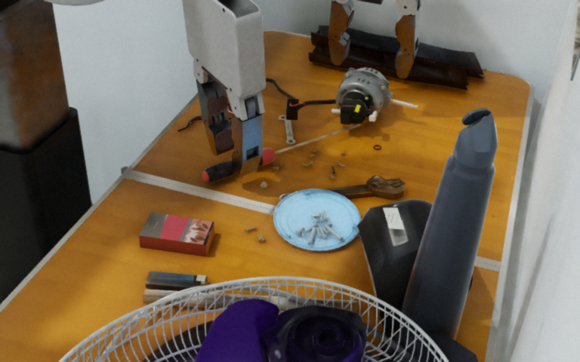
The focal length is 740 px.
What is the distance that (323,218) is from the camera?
3.504ft

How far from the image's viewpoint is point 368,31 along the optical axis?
157.0cm

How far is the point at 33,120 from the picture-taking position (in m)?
1.058

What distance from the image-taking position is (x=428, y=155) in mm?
1233

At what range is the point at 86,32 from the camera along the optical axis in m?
1.827

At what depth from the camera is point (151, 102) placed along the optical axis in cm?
188.2

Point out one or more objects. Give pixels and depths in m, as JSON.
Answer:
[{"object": "light blue round plate", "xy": [294, 204], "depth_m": 1.094}, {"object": "white fan guard", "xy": [72, 351], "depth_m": 0.743}, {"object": "adjustable wrench", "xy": [377, 185], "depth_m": 1.135}, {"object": "red cigarette pack", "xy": [168, 233], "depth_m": 1.011}, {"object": "silver fan motor", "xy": [372, 96], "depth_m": 1.259}]

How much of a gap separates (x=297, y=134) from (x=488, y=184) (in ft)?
1.919

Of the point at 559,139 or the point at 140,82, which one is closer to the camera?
the point at 559,139

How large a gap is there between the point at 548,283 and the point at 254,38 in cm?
48.1

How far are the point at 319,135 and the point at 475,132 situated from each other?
591 millimetres

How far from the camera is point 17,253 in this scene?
3.878 feet

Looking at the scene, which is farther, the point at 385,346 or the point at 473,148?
the point at 385,346

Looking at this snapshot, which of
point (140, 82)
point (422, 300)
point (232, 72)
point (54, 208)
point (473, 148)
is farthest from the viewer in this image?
point (140, 82)

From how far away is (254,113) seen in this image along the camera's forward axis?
102.9 cm

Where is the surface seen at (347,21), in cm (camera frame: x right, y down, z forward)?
(9.5, -26.7, 123.2)

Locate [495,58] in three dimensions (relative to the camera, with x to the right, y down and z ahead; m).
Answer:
(0.419, -0.251, 1.508)

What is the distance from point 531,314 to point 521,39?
86.3 cm
